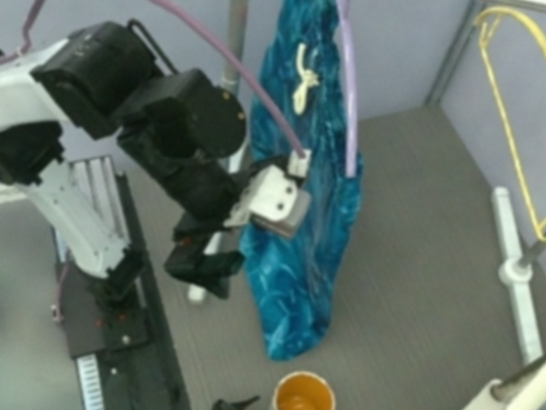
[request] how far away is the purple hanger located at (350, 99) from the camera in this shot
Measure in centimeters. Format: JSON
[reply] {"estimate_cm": 65.2}
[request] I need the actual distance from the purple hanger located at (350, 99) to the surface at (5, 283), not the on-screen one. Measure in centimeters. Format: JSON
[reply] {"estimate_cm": 68.9}
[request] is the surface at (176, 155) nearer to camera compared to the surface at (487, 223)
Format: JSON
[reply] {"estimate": true}
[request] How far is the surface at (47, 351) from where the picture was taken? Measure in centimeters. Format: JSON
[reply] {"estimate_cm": 90.5}
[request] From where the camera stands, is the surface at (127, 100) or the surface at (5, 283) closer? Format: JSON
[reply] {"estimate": "surface at (127, 100)"}
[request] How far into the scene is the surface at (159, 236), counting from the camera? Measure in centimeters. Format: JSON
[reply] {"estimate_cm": 104.9}
